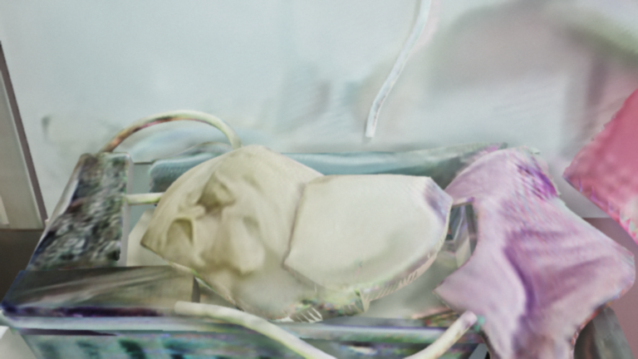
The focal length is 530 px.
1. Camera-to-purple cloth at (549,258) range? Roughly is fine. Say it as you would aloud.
twenty-six centimetres
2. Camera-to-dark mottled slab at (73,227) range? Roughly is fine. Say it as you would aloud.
thirty-one centimetres
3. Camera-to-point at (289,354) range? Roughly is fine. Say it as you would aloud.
twenty-six centimetres
